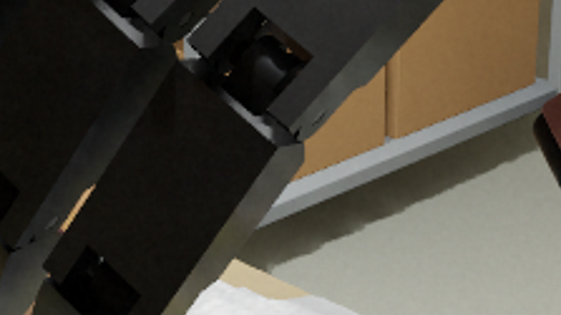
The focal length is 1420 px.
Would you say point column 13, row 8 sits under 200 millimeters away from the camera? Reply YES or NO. NO
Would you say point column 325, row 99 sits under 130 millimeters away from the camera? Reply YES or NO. NO
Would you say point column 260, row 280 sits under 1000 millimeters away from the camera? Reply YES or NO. YES
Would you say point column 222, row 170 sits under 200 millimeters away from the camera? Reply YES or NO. NO
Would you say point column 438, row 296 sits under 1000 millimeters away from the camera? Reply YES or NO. NO
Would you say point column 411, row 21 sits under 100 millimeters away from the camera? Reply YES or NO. NO
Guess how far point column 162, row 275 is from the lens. Around 291 millimeters.
